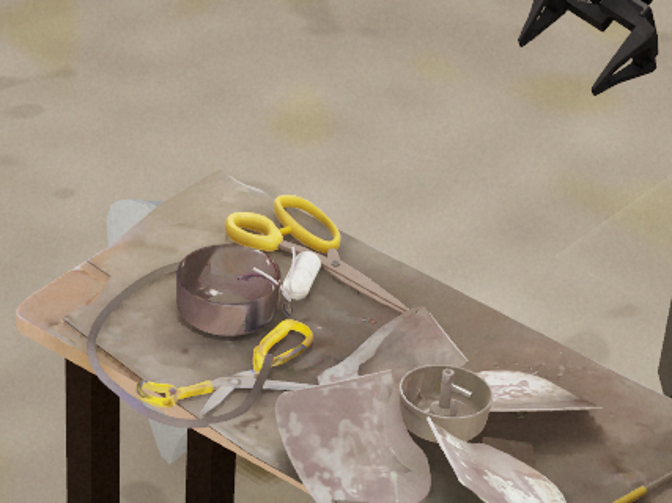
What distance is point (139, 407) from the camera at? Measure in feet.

I'd estimate 6.5 feet.

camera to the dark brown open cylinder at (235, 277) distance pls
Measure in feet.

Maybe 7.1 feet.

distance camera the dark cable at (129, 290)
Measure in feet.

Its depth is about 7.0 feet.

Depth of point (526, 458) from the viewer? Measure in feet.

Maybe 6.5 feet.

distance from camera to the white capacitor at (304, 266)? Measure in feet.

The camera is 7.1 feet from the white capacitor at (304, 266).

